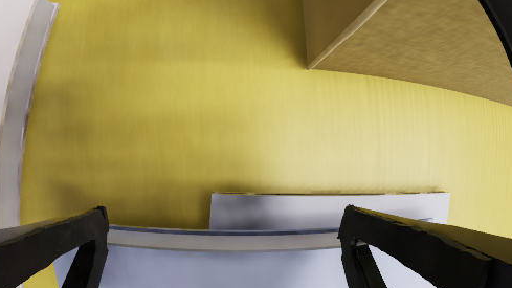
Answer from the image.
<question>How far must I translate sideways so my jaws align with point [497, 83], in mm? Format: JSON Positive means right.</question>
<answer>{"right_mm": 173}</answer>
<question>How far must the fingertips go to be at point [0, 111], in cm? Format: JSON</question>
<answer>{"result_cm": 14.0}</answer>
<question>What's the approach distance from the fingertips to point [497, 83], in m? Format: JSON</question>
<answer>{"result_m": 0.029}</answer>
